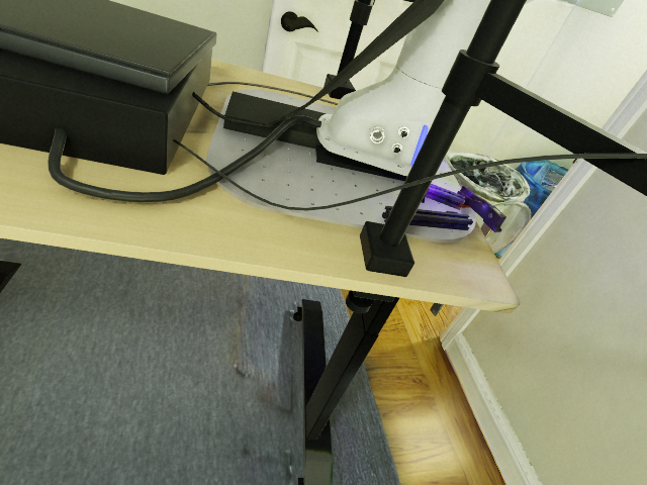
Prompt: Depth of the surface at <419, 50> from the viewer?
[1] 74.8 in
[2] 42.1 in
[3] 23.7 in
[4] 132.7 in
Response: [3] 23.7 in

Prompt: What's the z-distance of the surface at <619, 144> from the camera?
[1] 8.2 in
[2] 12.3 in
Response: [2] 12.3 in

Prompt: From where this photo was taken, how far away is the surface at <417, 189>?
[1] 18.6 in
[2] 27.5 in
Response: [1] 18.6 in

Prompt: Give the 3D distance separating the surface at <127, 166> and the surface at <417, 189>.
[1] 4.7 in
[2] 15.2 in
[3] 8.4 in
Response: [2] 15.2 in

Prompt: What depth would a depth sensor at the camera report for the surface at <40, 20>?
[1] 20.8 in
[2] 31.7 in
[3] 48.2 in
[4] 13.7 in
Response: [1] 20.8 in

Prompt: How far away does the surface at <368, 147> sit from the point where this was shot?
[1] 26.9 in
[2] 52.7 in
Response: [1] 26.9 in

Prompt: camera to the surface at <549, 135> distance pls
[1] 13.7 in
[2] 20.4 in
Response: [1] 13.7 in

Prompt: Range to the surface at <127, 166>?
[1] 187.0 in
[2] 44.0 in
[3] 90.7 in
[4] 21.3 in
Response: [4] 21.3 in

